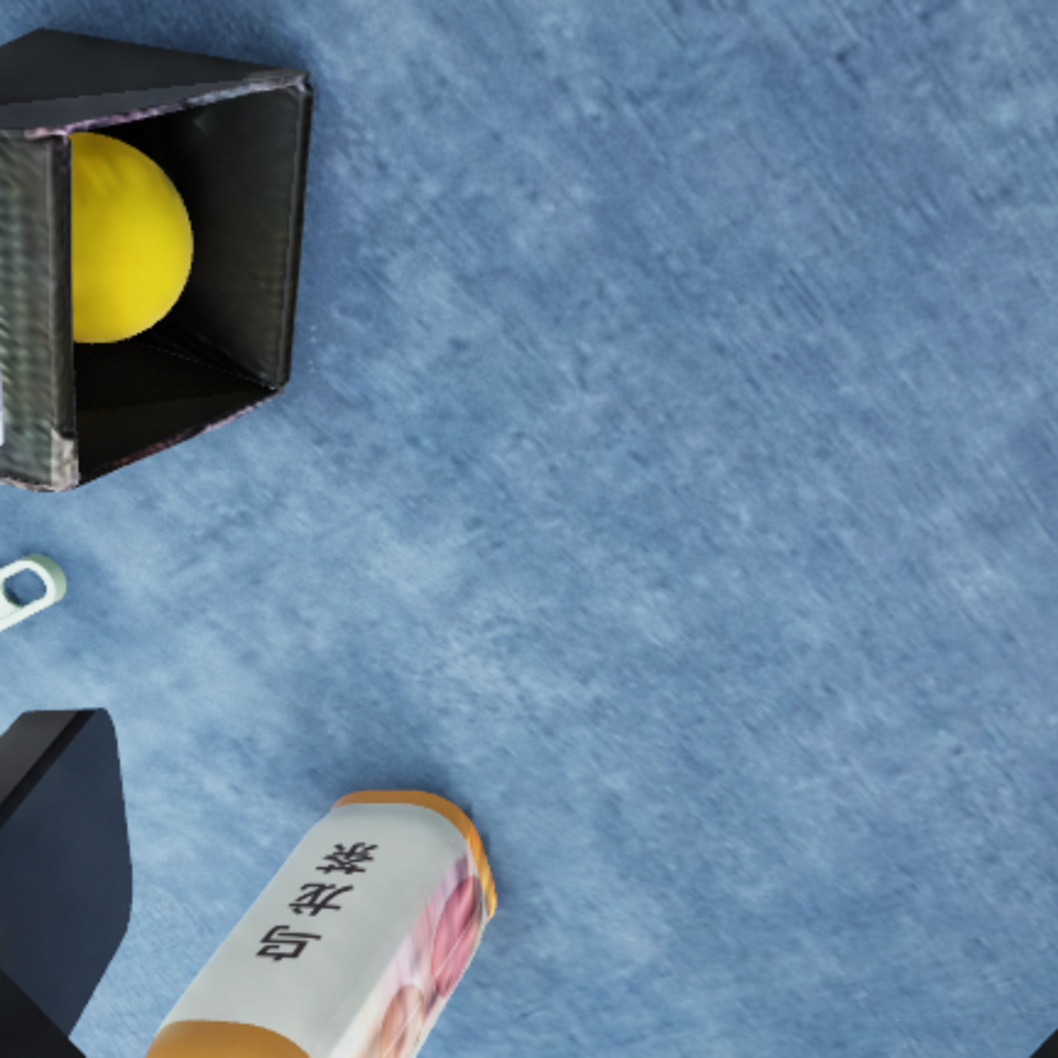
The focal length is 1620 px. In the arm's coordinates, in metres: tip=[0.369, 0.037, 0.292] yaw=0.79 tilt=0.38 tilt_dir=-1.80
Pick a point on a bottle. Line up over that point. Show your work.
Bottle: pixel (397, 926)
Going straight down, the gripper lands at: (975, 93)
Offset right in the picture ~ -0.160 m
Offset up in the picture ~ -0.257 m
Picture right, in the arm's axes = (cos(yaw), sin(yaw)) = (cos(0.79), sin(0.79)) = (0.704, 0.710)
Picture up, in the arm's axes = (-sin(yaw), cos(yaw)) = (-0.710, 0.704)
Move = offset right * picture right + offset up * picture up = -0.160 * (0.704, 0.710) + (-0.257) * (-0.710, 0.704) = (0.070, -0.295) m
New position = tip + move = (0.369, 0.037) + (0.070, -0.295) = (0.439, -0.258) m
Length of the move = sqrt(0.070**2 + (-0.295)**2) = 0.303 m
Lined up to begin with (within 0.02 m)? 0.303 >= 0.02, so no
